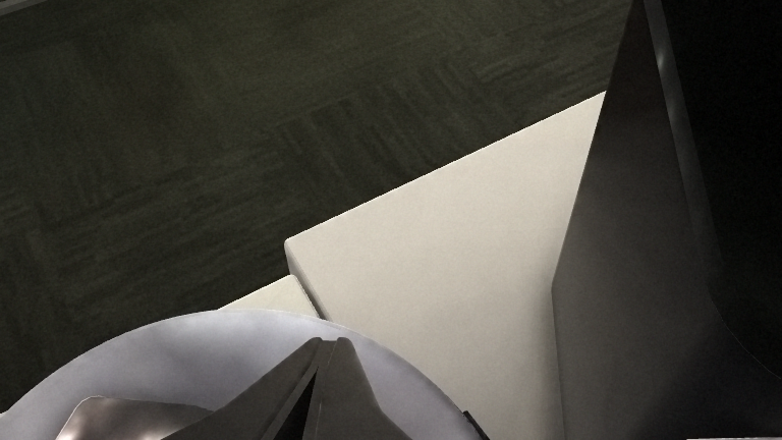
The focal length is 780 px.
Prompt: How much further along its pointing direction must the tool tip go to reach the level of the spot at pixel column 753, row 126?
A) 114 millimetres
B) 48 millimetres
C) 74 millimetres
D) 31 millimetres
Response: D

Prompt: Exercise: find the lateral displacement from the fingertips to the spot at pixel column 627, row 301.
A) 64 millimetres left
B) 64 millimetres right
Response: B

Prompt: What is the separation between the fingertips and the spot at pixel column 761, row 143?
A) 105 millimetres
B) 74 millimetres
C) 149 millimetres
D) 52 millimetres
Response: B

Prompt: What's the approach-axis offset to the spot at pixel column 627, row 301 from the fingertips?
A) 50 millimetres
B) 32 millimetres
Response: A

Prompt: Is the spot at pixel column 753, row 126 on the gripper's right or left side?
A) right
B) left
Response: A

